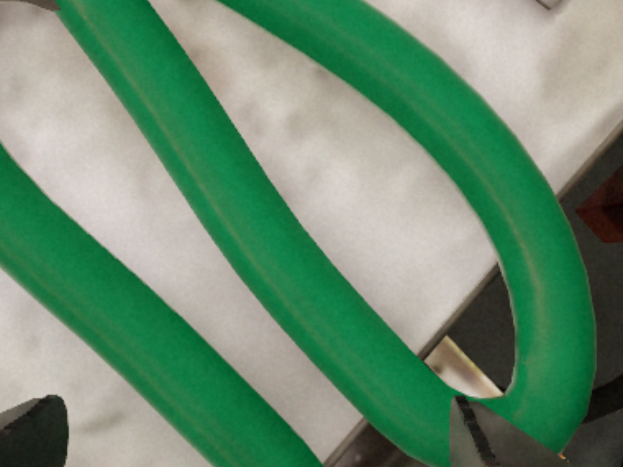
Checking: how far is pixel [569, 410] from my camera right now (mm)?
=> ~138 millimeters.
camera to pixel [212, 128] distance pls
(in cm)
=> ~13.5 centimeters.
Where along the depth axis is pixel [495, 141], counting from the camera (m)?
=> ~0.138 meters.
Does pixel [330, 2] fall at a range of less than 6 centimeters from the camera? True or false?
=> False.
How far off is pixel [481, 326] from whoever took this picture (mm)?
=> ~770 millimeters.
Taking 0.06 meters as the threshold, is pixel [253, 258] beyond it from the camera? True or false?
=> True.
